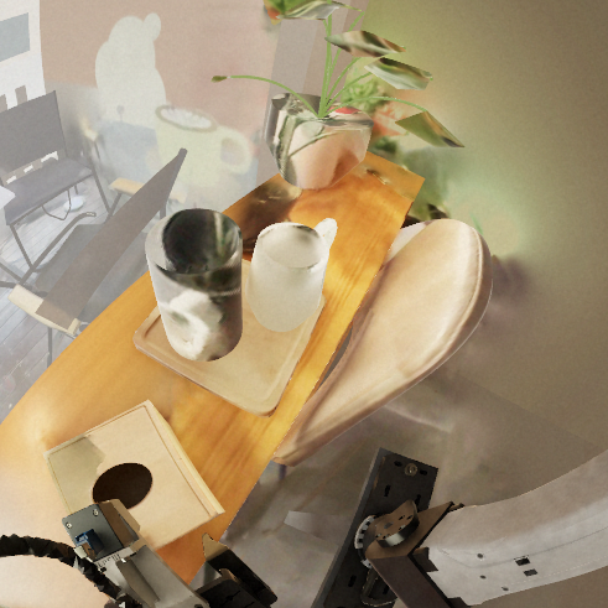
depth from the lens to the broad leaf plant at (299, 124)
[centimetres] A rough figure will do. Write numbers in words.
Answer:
forty-nine centimetres
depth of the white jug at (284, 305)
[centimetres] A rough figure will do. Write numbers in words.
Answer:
thirty-four centimetres
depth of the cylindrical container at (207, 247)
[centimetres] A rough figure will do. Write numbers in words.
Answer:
thirty-four centimetres
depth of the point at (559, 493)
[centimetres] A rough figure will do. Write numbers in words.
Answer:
ten centimetres
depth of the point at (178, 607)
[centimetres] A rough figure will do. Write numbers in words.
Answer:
eleven centimetres
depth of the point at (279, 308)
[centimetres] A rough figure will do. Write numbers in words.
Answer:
thirty-five centimetres
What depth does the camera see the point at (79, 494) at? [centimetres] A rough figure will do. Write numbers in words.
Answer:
eighteen centimetres
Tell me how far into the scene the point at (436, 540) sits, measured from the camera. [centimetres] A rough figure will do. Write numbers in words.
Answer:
fourteen centimetres
